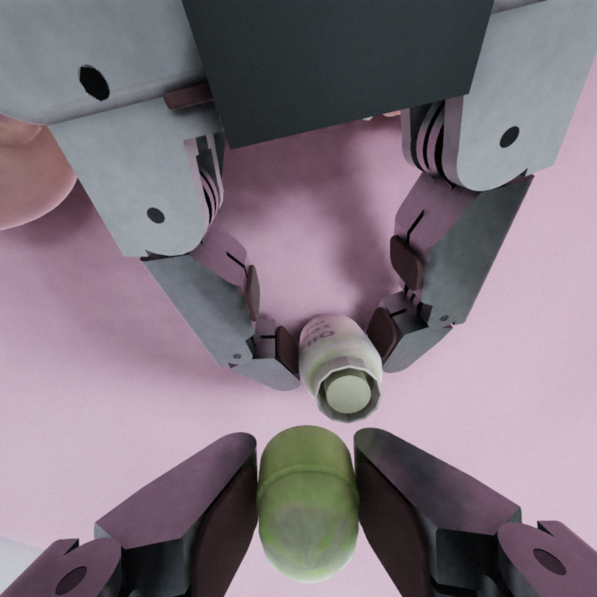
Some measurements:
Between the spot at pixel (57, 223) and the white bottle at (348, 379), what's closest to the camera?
white bottle at (348, 379)
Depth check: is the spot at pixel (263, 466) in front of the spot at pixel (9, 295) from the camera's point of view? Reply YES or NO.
YES
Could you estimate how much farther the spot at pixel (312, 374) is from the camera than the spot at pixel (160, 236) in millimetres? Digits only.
53
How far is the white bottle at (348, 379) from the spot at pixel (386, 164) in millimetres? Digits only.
150
